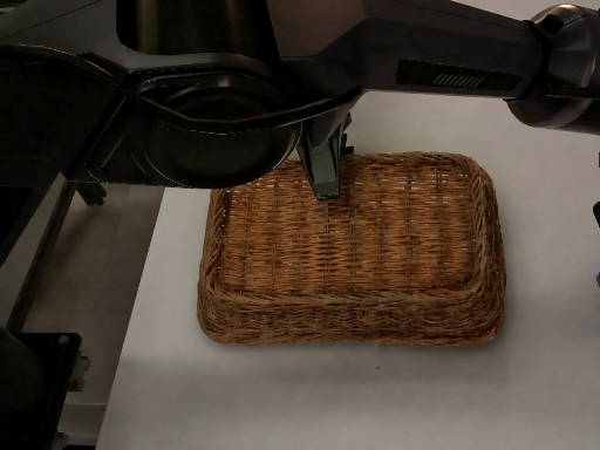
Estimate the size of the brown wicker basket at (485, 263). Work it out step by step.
Real size ≈ 28.1 cm
Edges: (202, 249), (503, 249)
Apparent size = 503 − 202 = 301 px
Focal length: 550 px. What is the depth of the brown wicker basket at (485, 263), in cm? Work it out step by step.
Distance = focal length × real size ÷ apparent size = 550 × 28.1 ÷ 301 = 51.3 cm
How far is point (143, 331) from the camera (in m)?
0.55
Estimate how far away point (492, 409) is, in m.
0.47
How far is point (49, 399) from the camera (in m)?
0.44
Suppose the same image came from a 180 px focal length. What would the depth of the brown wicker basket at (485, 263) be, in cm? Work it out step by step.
Distance = focal length × real size ÷ apparent size = 180 × 28.1 ÷ 301 = 16.8 cm
